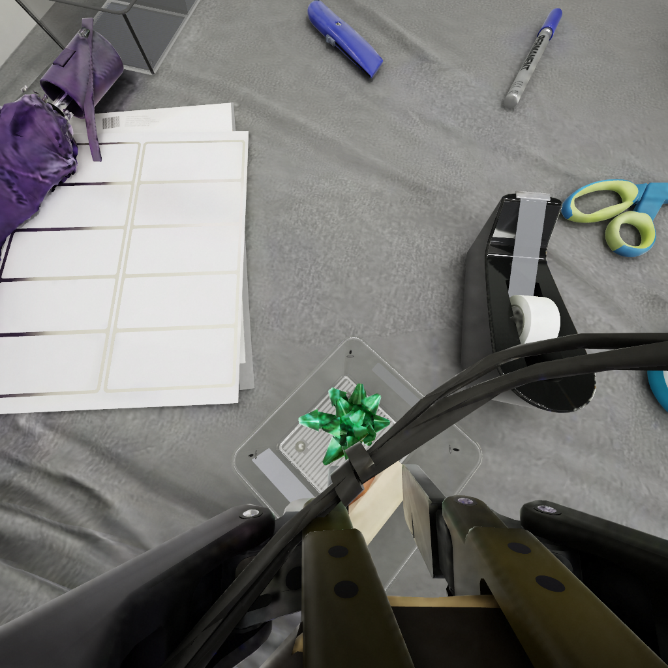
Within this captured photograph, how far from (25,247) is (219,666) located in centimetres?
35.9

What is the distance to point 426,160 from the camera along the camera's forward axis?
1.017ft

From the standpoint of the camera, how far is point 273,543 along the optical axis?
64mm

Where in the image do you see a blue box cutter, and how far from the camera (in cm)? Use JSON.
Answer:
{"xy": [359, 49], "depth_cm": 33.6}

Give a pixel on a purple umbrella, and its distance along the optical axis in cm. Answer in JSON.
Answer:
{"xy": [44, 141], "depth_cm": 26.1}

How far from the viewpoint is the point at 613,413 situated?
0.241 metres

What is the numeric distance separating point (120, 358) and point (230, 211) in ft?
0.530

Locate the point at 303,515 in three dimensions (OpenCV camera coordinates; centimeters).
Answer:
(-0.7, 4.2, 6.8)

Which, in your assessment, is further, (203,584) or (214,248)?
(214,248)

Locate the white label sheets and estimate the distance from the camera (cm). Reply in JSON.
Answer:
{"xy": [121, 238], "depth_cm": 27.0}

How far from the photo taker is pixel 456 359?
9.89 inches

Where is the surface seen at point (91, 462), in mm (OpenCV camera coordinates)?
(-182, 96, 221)

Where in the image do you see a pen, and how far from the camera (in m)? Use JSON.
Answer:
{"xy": [541, 45], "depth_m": 0.342}

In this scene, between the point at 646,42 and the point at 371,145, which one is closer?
the point at 371,145

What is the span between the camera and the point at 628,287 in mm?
274

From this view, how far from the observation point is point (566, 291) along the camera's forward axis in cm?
27.2

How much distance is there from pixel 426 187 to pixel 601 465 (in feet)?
0.932

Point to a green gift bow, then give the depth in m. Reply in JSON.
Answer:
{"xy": [351, 425], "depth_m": 0.223}

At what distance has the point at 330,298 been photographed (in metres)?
0.264

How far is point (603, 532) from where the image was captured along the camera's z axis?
63mm

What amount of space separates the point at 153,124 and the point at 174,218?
125mm

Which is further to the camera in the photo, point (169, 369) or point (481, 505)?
point (169, 369)
